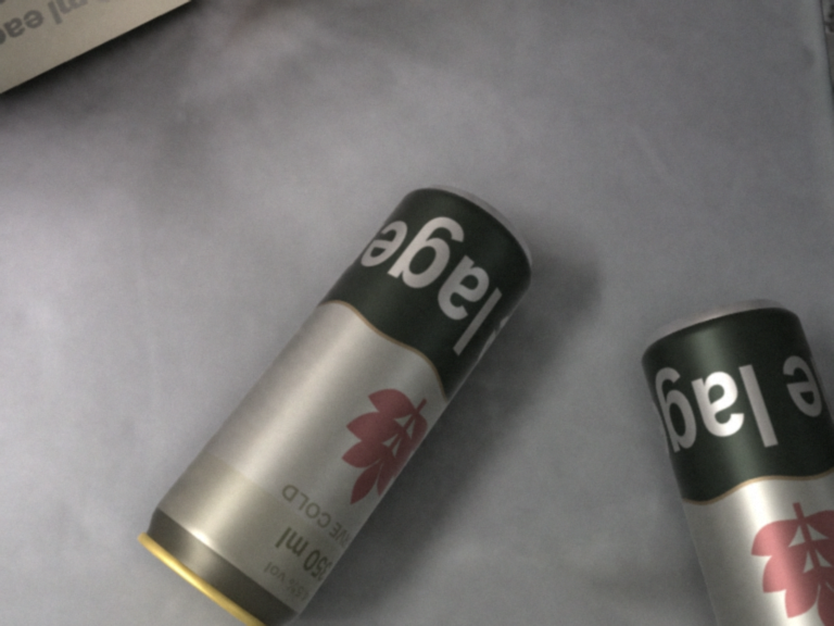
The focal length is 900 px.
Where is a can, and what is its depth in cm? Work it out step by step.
Position in the image: (287, 503)
Opposite edges: (203, 593), (493, 206)
Span in pixels = √((493 − 203)² + (593 − 206)²) = 484 px
Physical span ≈ 15.1 cm
Distance from the camera = focal length × physical span / span in pixels = 900 × 15.1 / 484 = 28.1 cm
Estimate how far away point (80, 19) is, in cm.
35.0
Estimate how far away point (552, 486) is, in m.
0.33
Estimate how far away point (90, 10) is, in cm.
34.9
